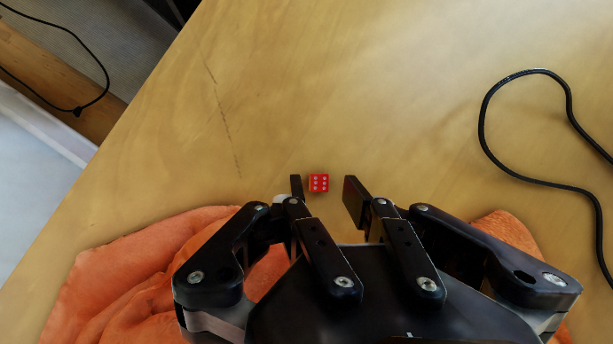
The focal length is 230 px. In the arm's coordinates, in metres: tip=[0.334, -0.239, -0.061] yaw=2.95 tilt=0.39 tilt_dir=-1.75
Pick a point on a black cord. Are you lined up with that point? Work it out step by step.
Black cord: at (569, 111)
Going straight down, the gripper lands at: (316, 185)
Error right in the picture ≈ 0.219 m
Error up in the picture ≈ 0.065 m
Picture right, in the arm's axes = (cos(yaw), sin(yaw)) = (cos(2.95), sin(2.95)) = (-0.982, 0.190)
Picture up, in the arm's axes = (-sin(yaw), cos(yaw)) = (-0.190, -0.982)
Move = error right * picture right + error up * picture up = 0.219 * (-0.982, 0.190) + 0.065 * (-0.190, -0.982) = (-0.227, -0.022) m
Target = tip + move = (0.334, -0.239) + (-0.227, -0.022) = (0.107, -0.261) m
Length of the move = sqrt((-0.227)^2 + (-0.022)^2) = 0.228 m
Lined up (within 0.02 m)? 0.228 >= 0.02, so no
